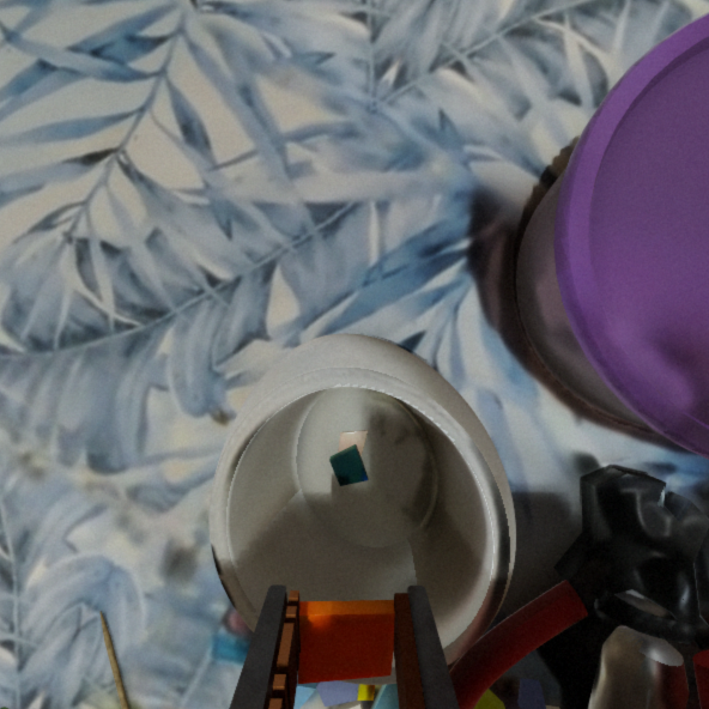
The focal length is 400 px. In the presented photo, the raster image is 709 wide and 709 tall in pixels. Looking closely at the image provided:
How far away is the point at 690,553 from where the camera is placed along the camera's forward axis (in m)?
0.17

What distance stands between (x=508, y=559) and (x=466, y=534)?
0.02m

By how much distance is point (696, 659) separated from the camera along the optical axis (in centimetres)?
16.9

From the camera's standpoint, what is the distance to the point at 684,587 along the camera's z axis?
17.0 cm

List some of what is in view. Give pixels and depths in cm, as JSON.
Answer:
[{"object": "loose teal tile", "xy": [351, 472], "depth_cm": 17.6}, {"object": "loose orange tile", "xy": [355, 641], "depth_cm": 9.0}, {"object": "clear plastic bottle", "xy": [646, 685], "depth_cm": 15.7}, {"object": "red handled tile nippers", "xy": [618, 514], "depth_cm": 17.1}]

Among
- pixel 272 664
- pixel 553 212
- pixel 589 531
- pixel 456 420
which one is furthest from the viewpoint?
pixel 589 531

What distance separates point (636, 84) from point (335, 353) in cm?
12.4

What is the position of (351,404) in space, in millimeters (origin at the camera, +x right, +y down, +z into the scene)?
(-2, 23, 181)

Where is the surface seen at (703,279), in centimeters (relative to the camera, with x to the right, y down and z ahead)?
(10.8, -2.3, 12.6)

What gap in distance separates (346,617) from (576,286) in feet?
0.36

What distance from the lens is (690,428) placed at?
120 millimetres

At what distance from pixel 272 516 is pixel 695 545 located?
179 mm

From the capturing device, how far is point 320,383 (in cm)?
11.6

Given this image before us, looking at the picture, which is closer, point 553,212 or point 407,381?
point 407,381

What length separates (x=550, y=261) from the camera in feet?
0.48

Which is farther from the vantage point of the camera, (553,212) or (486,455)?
(553,212)

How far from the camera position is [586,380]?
0.15 metres

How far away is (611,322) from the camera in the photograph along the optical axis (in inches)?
4.98
